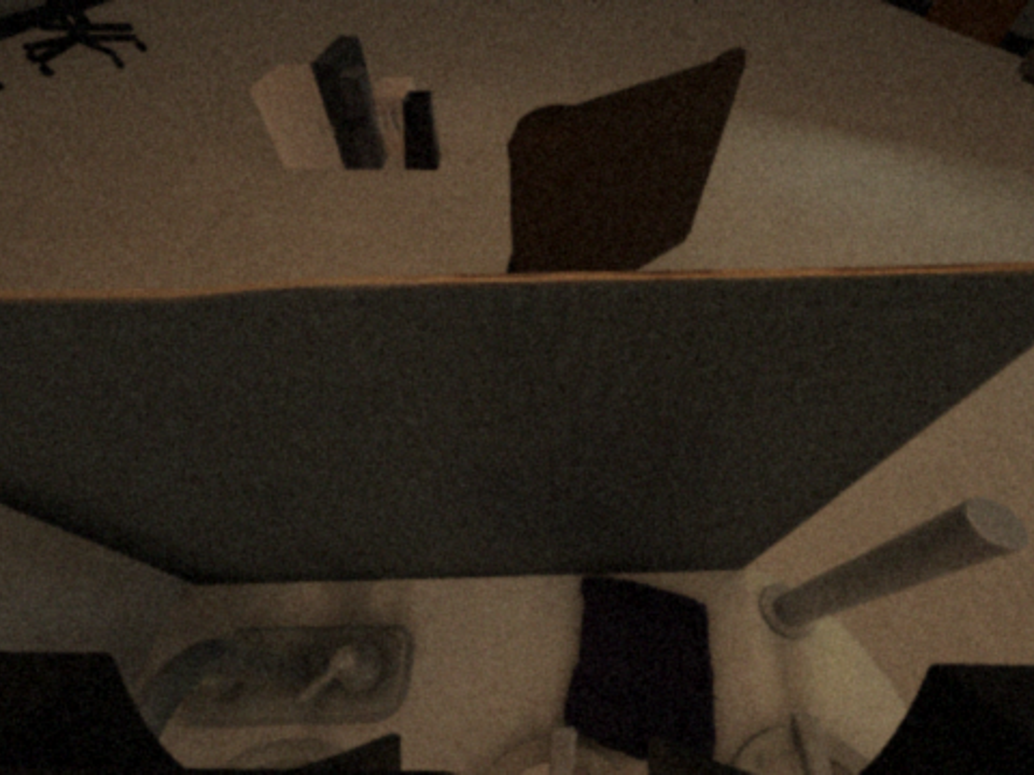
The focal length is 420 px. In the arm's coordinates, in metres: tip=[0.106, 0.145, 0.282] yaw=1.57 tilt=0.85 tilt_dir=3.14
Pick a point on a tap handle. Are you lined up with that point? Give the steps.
Tap handle: pixel (365, 657)
Going straight down, the gripper lands at: (526, 734)
Offset right in the picture ~ -0.113 m
Offset up in the picture ~ 0.042 m
Picture right, in the arm's axes = (cos(yaw), sin(yaw)) = (cos(1.57), sin(1.57)) = (0.001, 1.000)
Picture up, in the arm's axes = (-sin(yaw), cos(yaw)) = (-1.000, 0.001)
Move = offset right * picture right + offset up * picture up = -0.113 * (0.001, 1.000) + 0.042 * (-1.000, 0.001) = (-0.042, -0.113) m
Goal = tip + move = (0.106, 0.145) + (-0.042, -0.113) = (0.064, 0.032) m
Distance to move = sqrt((-0.042)**2 + (-0.113)**2) = 0.121 m
Lined up (within 0.02 m)? 0.121 >= 0.02, so no
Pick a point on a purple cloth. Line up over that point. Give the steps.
Purple cloth: pixel (653, 685)
Going straight down, the gripper lands at: (526, 734)
Offset right in the picture ~ 0.093 m
Offset up in the picture ~ 0.029 m
Picture right, in the arm's axes = (cos(yaw), sin(yaw)) = (cos(1.57), sin(1.57)) = (0.001, 1.000)
Picture up, in the arm's axes = (-sin(yaw), cos(yaw)) = (-1.000, 0.001)
Move = offset right * picture right + offset up * picture up = 0.093 * (0.001, 1.000) + 0.029 * (-1.000, 0.001) = (-0.029, 0.093) m
Goal = tip + move = (0.106, 0.145) + (-0.029, 0.093) = (0.077, 0.238) m
Distance to move = sqrt((-0.029)**2 + 0.093**2) = 0.097 m
Lined up already (within 0.02 m)? 0.097 >= 0.02, so no
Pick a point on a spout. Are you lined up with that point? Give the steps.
Spout: pixel (169, 683)
Going straight down, the gripper lands at: (526, 734)
Offset right in the picture ~ -0.162 m
Offset up in the picture ~ 0.020 m
Picture right, in the arm's axes = (cos(yaw), sin(yaw)) = (cos(1.57), sin(1.57)) = (0.001, 1.000)
Picture up, in the arm's axes = (-sin(yaw), cos(yaw)) = (-1.000, 0.001)
Move = offset right * picture right + offset up * picture up = -0.162 * (0.001, 1.000) + 0.020 * (-1.000, 0.001) = (-0.020, -0.162) m
Goal = tip + move = (0.106, 0.145) + (-0.020, -0.162) = (0.086, -0.017) m
Distance to move = sqrt((-0.020)**2 + (-0.162)**2) = 0.163 m
Lined up (within 0.02 m)? 0.163 >= 0.02, so no
